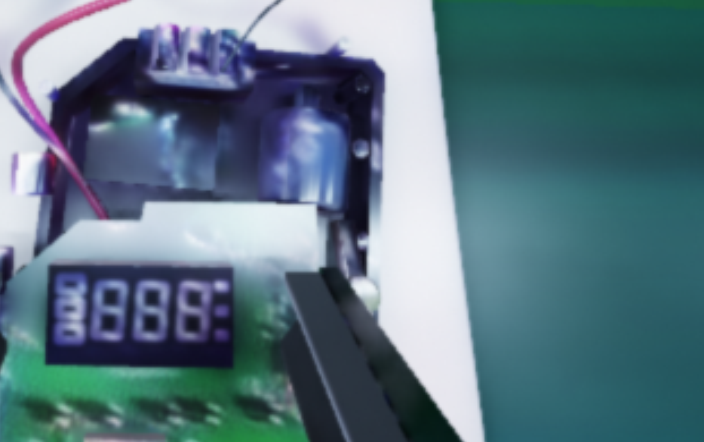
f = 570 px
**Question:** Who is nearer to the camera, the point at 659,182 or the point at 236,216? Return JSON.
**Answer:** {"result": "point at 236,216"}

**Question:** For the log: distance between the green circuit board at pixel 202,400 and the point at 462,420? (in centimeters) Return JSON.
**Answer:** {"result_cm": 9.7}

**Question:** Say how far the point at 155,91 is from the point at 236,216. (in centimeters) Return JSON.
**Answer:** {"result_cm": 5.2}

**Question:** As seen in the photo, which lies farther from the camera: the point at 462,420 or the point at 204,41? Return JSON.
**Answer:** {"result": "point at 462,420"}

